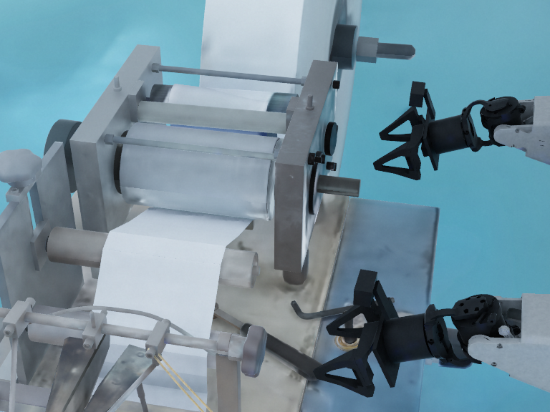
Measured from the camera, the spot at (12, 170) is one hundred twenty-nine centimetres away.
Checking the dark grey hex key at (329, 312) against the curved grey cable at (158, 318), the farther from the camera turns out to be the dark grey hex key.
As far as I can tell, the spot at (464, 310) is one hundred eighteen centimetres from the camera.
